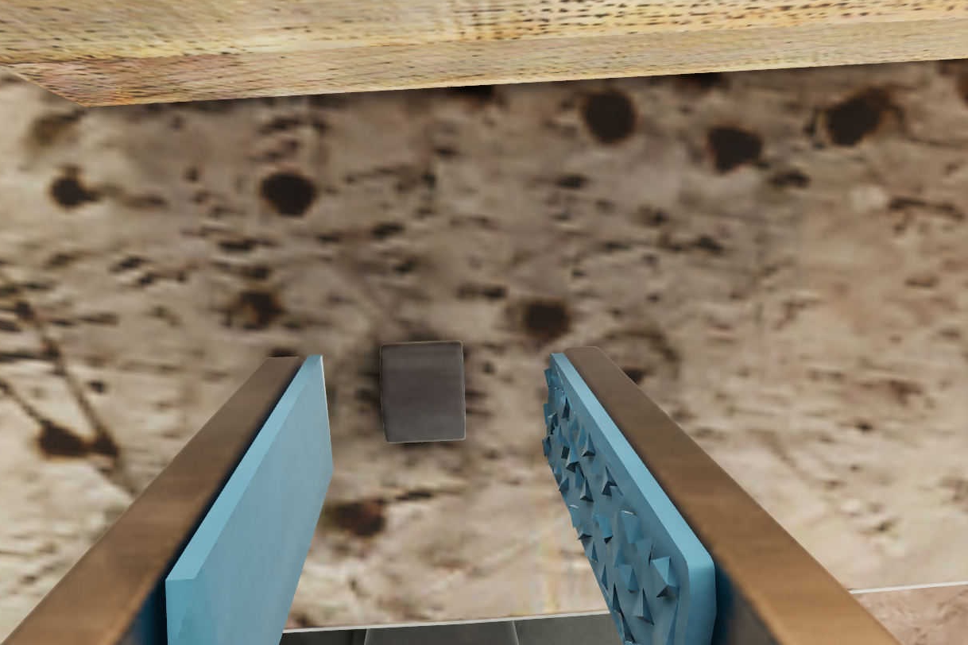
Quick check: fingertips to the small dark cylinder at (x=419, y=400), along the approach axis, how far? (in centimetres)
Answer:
Around 1.8 centimetres.
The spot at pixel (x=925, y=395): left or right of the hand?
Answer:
Right.
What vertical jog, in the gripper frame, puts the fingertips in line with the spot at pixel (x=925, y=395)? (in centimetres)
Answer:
Down: 1.0 centimetres.
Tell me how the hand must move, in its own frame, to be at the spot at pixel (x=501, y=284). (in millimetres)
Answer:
Right: 14 millimetres, up: 14 millimetres and forward: 32 millimetres.
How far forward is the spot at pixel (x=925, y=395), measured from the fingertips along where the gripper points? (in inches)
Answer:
Around 1.1 inches.
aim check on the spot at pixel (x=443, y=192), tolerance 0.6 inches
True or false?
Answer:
False.
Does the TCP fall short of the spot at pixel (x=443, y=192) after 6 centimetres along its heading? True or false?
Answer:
False.
